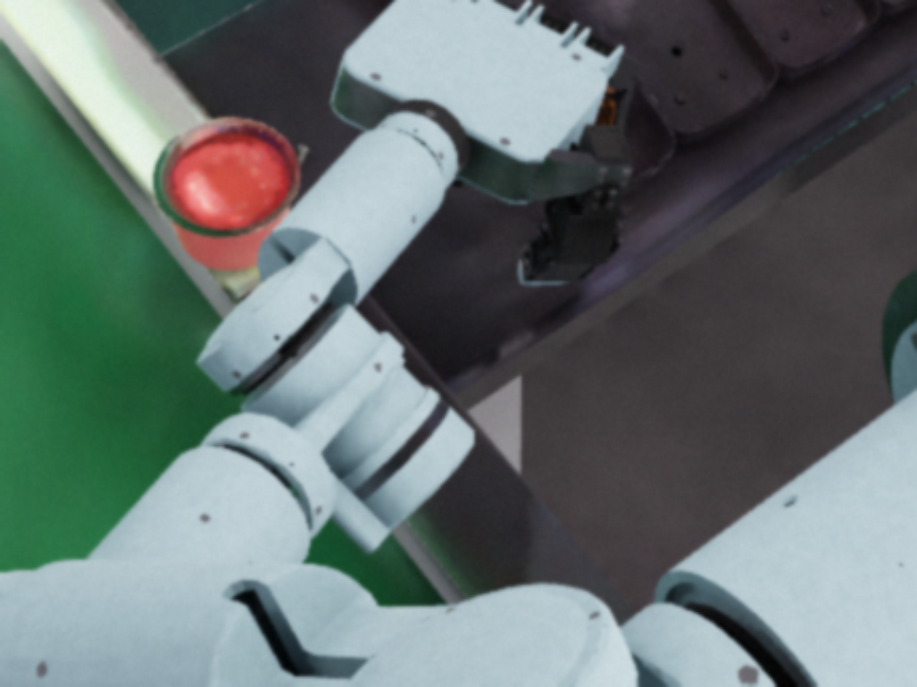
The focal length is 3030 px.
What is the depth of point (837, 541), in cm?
92.1
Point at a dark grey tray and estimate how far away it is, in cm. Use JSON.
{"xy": [645, 7], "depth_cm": 164.7}
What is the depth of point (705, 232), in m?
1.62
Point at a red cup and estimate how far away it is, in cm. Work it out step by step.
Pixel: (224, 224)
Endpoints: (183, 248), (261, 123)
Span in the image = sqrt((261 - 183)^2 + (248 - 123)^2) = 147 px
Physical span: about 7.5 cm
Distance from the camera = focal length * physical span / span in the image = 3030 * 7.5 / 147 = 154.6 cm
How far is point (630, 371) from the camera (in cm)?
245.3
